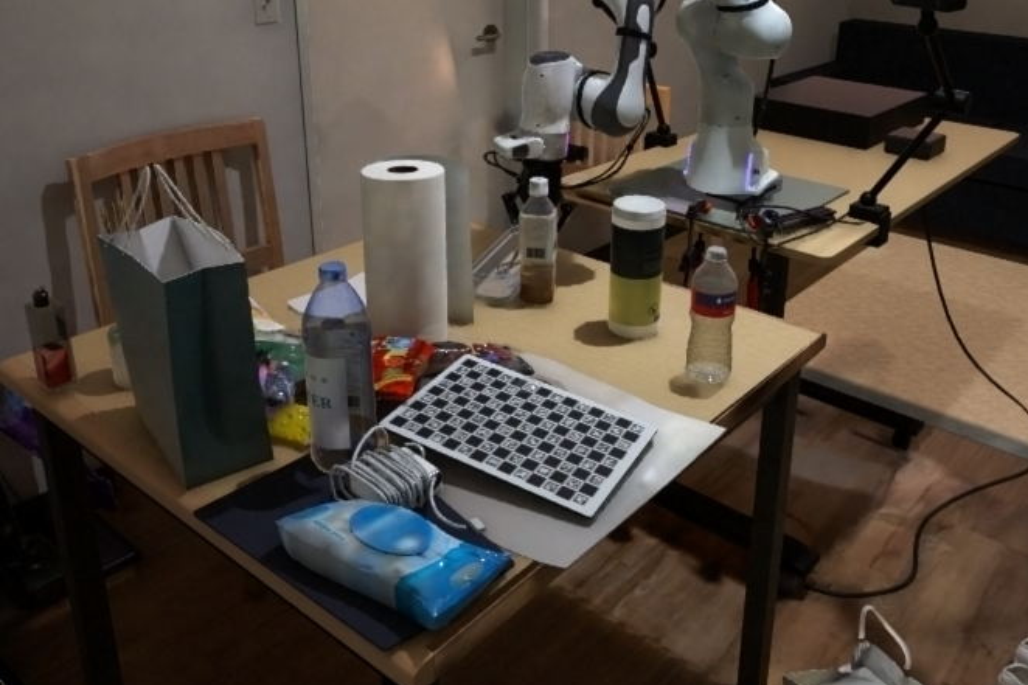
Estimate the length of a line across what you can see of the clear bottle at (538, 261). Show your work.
Real size ≈ 18.9 cm
Endpoints: (538, 196), (538, 304)
Size in pixels = 304 - 196 = 108 px
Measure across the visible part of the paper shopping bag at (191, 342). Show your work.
Real size ≈ 33.8 cm
Endpoints: (164, 219), (222, 478)
Size in pixels = √((222 - 164)² + (478 - 219)²) = 265 px
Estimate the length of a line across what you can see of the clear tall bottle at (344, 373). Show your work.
Real size ≈ 7.7 cm
Endpoints: (306, 376), (374, 371)
Size in pixels = √((374 - 306)² + (376 - 371)²) = 68 px
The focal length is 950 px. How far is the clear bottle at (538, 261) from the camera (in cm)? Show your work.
Depth = focal length · real size / size in pixels = 950 · 18.9 / 108 = 166.2 cm
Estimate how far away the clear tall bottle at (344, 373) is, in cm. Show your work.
Depth = focal length · real size / size in pixels = 950 · 7.7 / 68 = 107.6 cm
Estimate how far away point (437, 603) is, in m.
0.900
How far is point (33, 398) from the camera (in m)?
1.324
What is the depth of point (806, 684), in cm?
162.8
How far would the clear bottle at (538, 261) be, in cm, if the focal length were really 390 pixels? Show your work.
Depth = focal length · real size / size in pixels = 390 · 18.9 / 108 = 68.2 cm
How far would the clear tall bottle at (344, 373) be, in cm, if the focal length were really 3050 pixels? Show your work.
Depth = focal length · real size / size in pixels = 3050 · 7.7 / 68 = 345.4 cm
